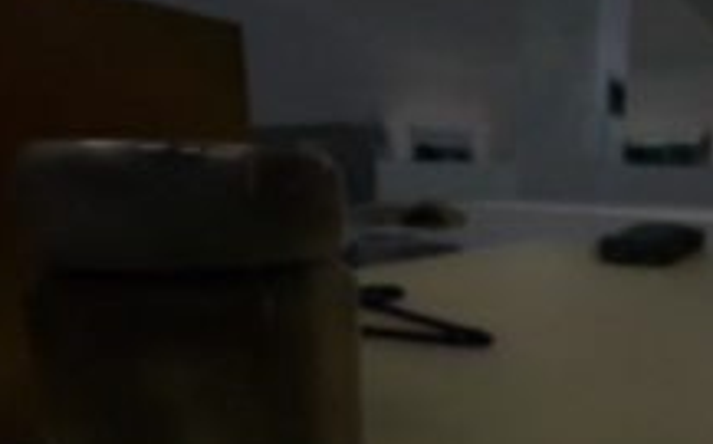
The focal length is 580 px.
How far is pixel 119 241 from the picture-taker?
0.442 ft

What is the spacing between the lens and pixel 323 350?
0.480 ft

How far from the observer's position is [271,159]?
14.2 cm

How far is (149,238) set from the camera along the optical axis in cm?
13.4

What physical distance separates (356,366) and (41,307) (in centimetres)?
6.6

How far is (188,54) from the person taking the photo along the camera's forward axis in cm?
41.9

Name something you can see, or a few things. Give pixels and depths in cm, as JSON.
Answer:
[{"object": "black clothes hanger", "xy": [372, 330], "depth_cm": 55.7}]

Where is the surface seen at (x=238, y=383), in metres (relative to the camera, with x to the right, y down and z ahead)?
(-0.024, 0.036, 0.136)

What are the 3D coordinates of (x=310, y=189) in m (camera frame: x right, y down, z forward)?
(-0.008, -0.006, 0.146)

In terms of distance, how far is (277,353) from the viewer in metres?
0.14

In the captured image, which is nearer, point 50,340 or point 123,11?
point 50,340

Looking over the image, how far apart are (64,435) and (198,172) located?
0.07 m

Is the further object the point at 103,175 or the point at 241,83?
the point at 241,83

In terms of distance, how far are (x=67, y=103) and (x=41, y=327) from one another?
0.828 feet

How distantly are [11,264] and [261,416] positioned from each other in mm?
255

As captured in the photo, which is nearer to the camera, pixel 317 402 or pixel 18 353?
pixel 317 402

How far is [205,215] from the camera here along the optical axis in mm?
134

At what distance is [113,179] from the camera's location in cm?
13.4
